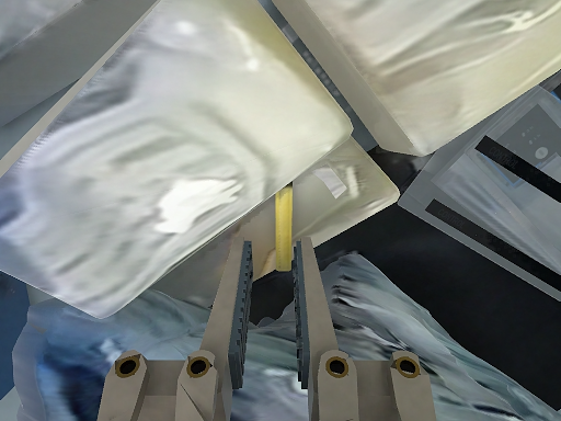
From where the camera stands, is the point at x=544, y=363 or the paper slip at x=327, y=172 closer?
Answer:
The paper slip at x=327, y=172.
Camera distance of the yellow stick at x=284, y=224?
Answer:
About 20.5 cm.
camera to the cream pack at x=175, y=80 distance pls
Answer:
About 12.9 cm.
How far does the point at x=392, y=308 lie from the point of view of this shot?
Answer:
About 21.9 cm.
